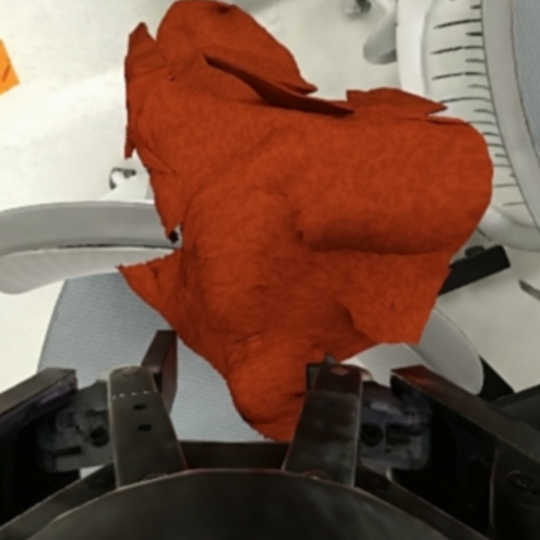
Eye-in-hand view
1. How far is the rust-red towel seen at 245,288 to the surface at 419,180?
[A] 6.1 centimeters [B] 3.8 centimeters
A
2. Distance of the surface at 324,197 from camera < 25 centimeters?
[A] No [B] Yes
B
3. What's the depth to the rust-red towel seen at 245,288?
[A] 13.5 centimeters [B] 6.4 centimeters
A
4. Give me the depth of the surface at 401,332.
[A] 32.1 centimeters [B] 18.2 centimeters [C] 56.7 centimeters [D] 100.2 centimeters
B
